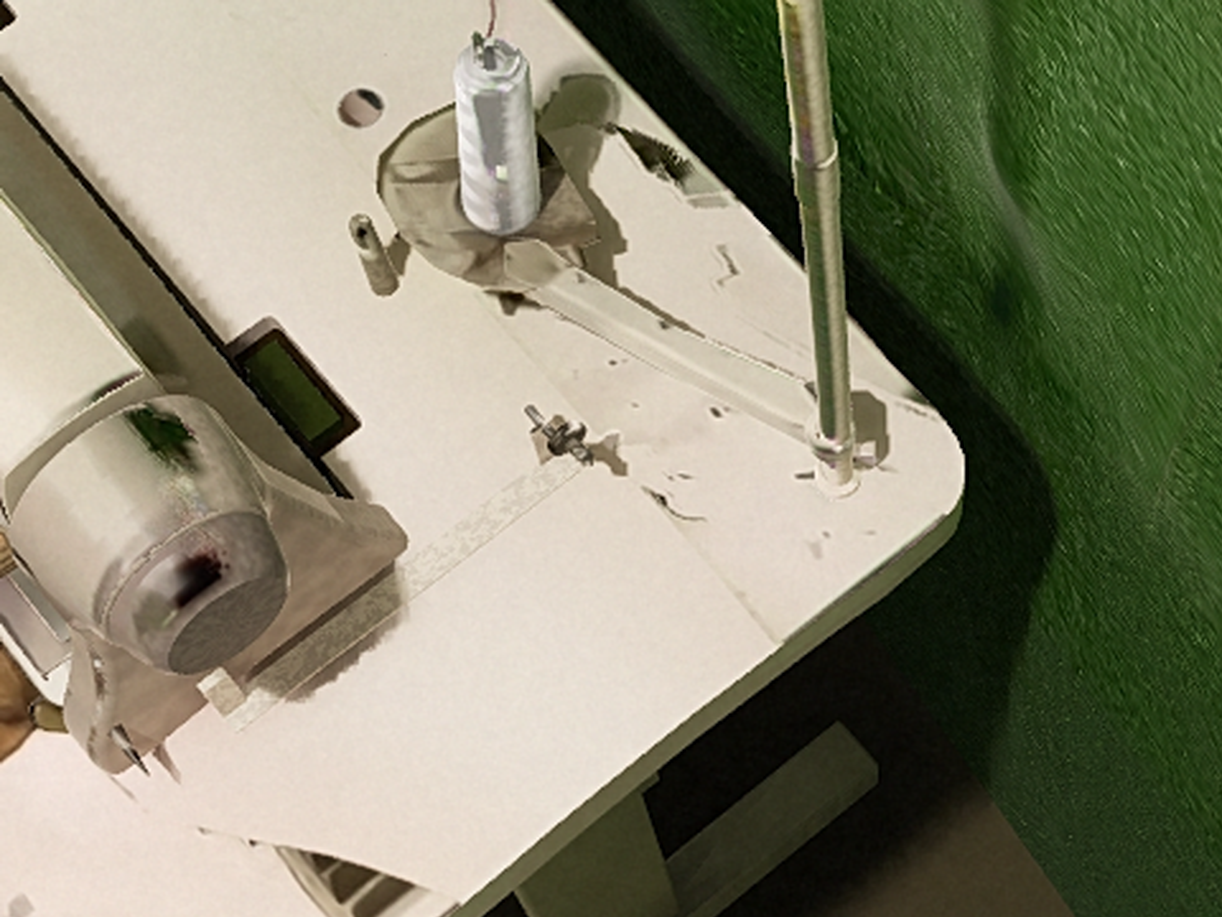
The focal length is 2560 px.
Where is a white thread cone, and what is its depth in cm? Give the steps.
Position in the image: (510, 128)
Edge pixels: (458, 138), (534, 134)
Size in pixels = sqrt((534 - 458)^2 + (138 - 134)^2) = 76 px
True size: about 3.8 cm
Distance from the camera = focal length * true size / size in pixels = 2560 * 3.8 / 76 = 128.0 cm
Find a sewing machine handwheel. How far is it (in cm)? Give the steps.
Position in the image: (189, 579)
Edge pixels: (129, 653), (277, 542)
Size in pixels = sqrt((277 - 129)^2 + (653 - 542)^2) = 185 px
True size: about 7.9 cm
Distance from the camera = focal length * true size / size in pixels = 2560 * 7.9 / 185 = 109.3 cm
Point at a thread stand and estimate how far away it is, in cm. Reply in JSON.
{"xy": [428, 166], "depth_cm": 133.7}
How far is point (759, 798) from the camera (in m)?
1.99
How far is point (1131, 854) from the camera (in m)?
1.72
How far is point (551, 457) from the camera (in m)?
1.32
